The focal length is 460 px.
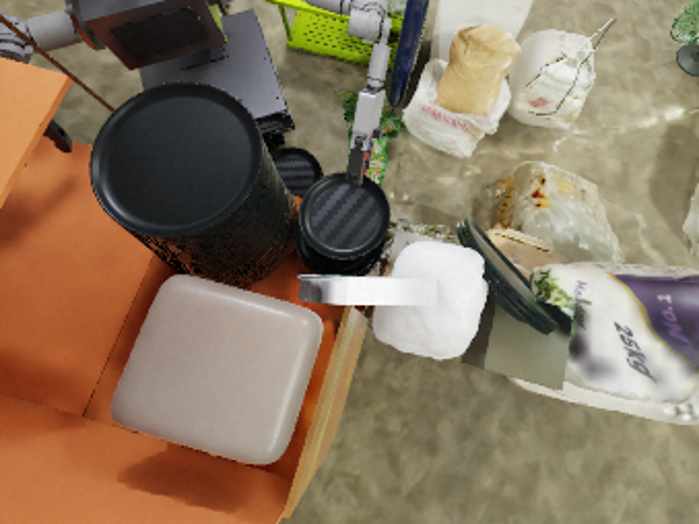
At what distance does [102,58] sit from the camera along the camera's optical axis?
239.1 centimetres

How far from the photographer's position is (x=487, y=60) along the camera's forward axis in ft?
5.348

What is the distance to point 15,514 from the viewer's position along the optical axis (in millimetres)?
884

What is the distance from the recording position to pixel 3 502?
0.912m

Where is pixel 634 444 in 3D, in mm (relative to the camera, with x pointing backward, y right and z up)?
(-1893, 1185, -739)

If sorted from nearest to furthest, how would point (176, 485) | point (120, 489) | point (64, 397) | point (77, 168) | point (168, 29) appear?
point (120, 489) < point (176, 485) < point (168, 29) < point (64, 397) < point (77, 168)

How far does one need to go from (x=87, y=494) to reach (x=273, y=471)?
1.574ft

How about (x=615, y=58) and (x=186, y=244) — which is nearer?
(x=186, y=244)

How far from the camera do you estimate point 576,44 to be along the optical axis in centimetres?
170.9

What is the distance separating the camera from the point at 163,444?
4.551 ft

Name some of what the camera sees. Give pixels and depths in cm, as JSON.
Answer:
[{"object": "green fan", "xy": [691, 17], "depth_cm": 189.5}, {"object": "white bag", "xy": [551, 42], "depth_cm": 172.1}, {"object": "white sack", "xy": [429, 124], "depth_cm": 196.2}]

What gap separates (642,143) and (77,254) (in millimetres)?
2408

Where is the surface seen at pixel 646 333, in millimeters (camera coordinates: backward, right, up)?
(-1291, 876, -204)

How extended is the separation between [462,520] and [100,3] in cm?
215.5

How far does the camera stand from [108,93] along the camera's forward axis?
2.355 metres

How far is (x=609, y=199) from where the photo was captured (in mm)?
2047

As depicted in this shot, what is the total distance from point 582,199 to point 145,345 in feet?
5.420

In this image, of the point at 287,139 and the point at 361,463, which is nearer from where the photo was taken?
the point at 361,463
